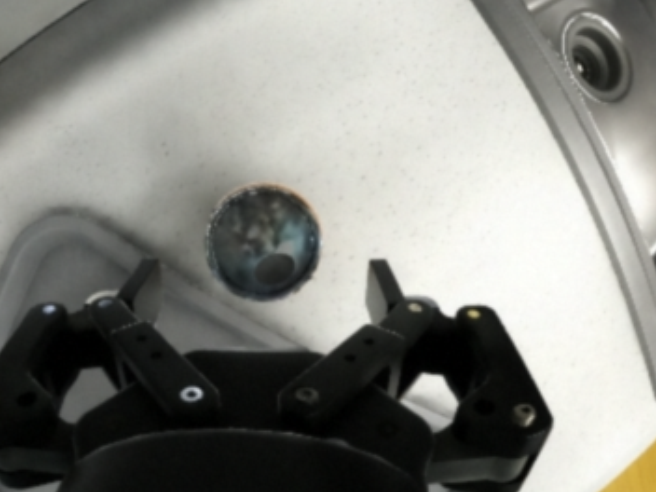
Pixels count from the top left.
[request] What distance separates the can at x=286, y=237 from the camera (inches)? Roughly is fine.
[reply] roughly 8 in
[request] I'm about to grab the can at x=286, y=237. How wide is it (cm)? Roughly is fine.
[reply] roughly 5 cm
